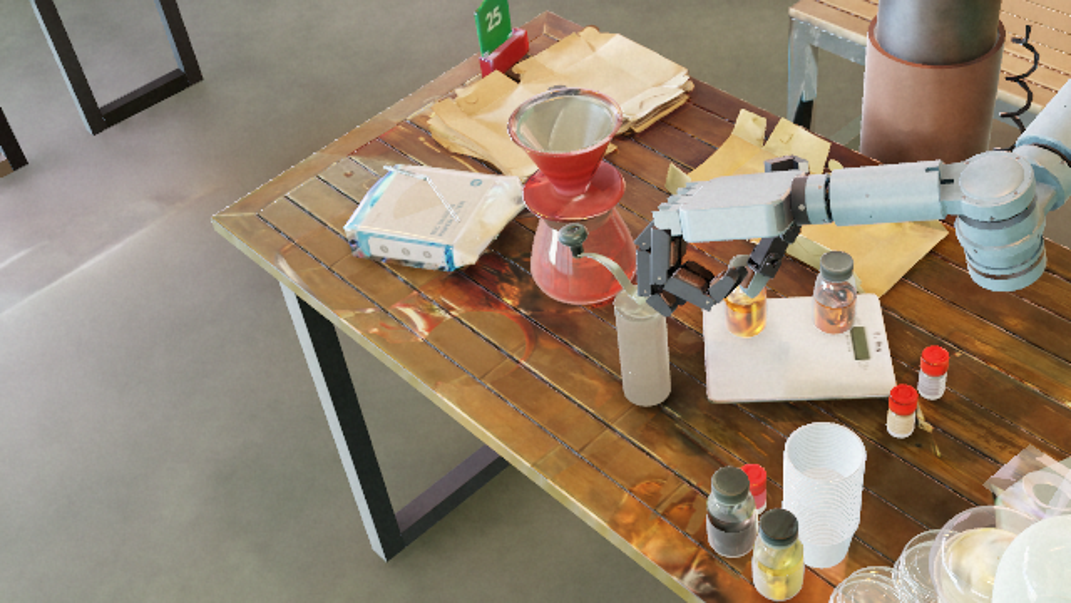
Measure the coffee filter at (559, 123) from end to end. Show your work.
True size: about 10.1 cm
Opposite edges: (517, 123), (614, 123)
Apparent size = 614 - 517 = 97 px
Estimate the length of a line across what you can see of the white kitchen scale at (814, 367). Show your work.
True size: about 18.6 cm
Opposite edges: (704, 354), (888, 345)
Apparent size = sqrt((888 - 704)^2 + (354 - 345)^2) = 184 px
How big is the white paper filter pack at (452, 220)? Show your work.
True size: about 18.3 cm
Opposite edges: (356, 210), (506, 226)
Apparent size = sqrt((506 - 356)^2 + (226 - 210)^2) = 151 px
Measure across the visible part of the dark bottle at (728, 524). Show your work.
True size: about 4.6 cm
Opposite edges: (706, 524), (758, 524)
Apparent size = 758 - 706 = 52 px
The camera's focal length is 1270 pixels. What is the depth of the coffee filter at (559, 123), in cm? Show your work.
Distance from the camera = focal length * true size / apparent size = 1270 * 10.1 / 97 = 132.2 cm
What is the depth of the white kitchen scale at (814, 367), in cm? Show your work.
Distance from the camera = focal length * true size / apparent size = 1270 * 18.6 / 184 = 128.4 cm
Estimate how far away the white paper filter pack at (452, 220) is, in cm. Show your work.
Distance from the camera = focal length * true size / apparent size = 1270 * 18.3 / 151 = 153.9 cm
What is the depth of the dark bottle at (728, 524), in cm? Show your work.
Distance from the camera = focal length * true size / apparent size = 1270 * 4.6 / 52 = 112.3 cm
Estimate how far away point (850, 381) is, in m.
1.261
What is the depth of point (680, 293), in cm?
110.7
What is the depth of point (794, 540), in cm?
106.0
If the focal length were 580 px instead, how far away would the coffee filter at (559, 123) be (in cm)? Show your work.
Distance from the camera = focal length * true size / apparent size = 580 * 10.1 / 97 = 60.4 cm
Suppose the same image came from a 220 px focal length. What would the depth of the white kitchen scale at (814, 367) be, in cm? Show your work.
Distance from the camera = focal length * true size / apparent size = 220 * 18.6 / 184 = 22.2 cm
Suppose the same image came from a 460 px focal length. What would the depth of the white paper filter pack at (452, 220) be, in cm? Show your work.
Distance from the camera = focal length * true size / apparent size = 460 * 18.3 / 151 = 55.7 cm
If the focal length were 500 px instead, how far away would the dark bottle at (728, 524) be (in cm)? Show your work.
Distance from the camera = focal length * true size / apparent size = 500 * 4.6 / 52 = 44.2 cm
